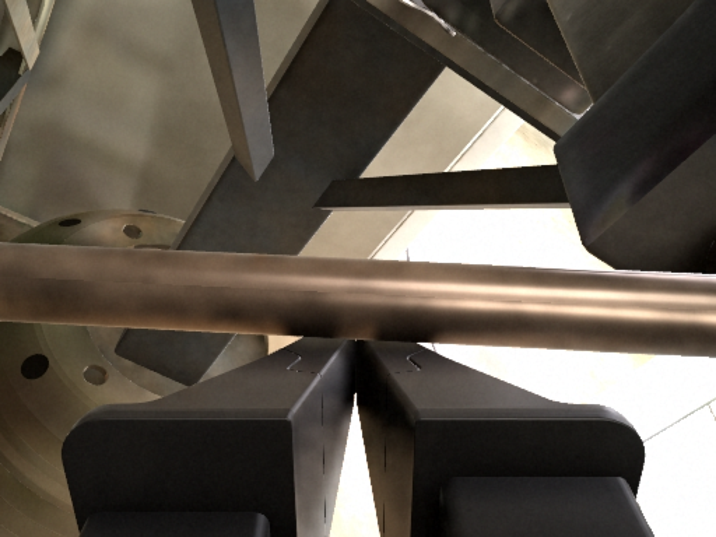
Question: quick q: the surface at (206, 174) farther from cam than the surface at (376, 10)?
Answer: Yes.

Question: Say the depth of the surface at (98, 197). In cm, please.
Answer: 123.7

Question: Depth to the surface at (379, 494), please. In cm, please.
Answer: 11.6

Question: Need to know the nearer one: the surface at (248, 513) or the surface at (593, 218).
Answer: surface at (248, 513)

